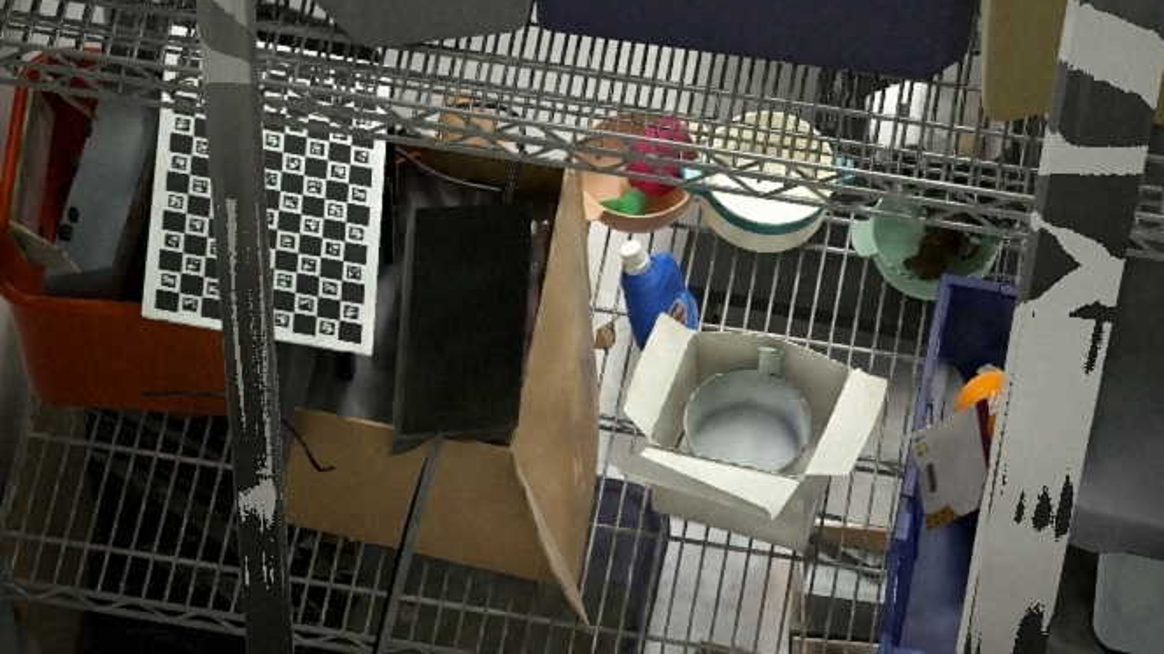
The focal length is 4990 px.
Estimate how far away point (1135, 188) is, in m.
2.589
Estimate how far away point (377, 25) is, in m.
3.662
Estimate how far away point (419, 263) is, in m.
4.249
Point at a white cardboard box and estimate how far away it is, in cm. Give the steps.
Location: (689, 360)
Edges: (625, 399), (853, 463)
Size in the image = √((853 - 625)² + (463 - 399)²) = 237 px
Real size ≈ 20.5 cm
Distance from the camera = focal length × real size / size in the image = 4990 × 20.5 / 237 = 431.6 cm
